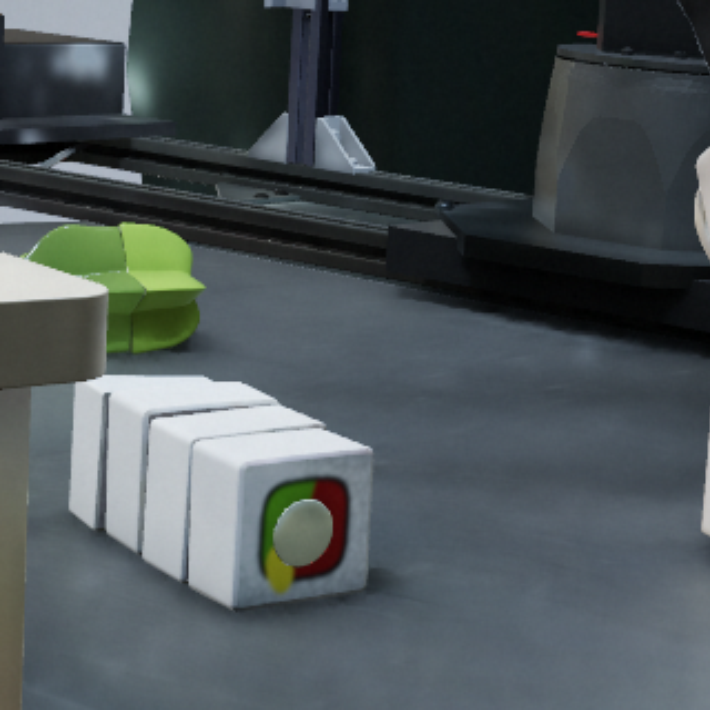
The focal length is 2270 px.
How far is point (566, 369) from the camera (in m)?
0.825
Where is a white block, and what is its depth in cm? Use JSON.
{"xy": [123, 504], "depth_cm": 55.8}
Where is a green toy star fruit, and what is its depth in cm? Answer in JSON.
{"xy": [160, 307], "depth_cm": 79.8}
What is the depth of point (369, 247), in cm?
101.2
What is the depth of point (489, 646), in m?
0.508
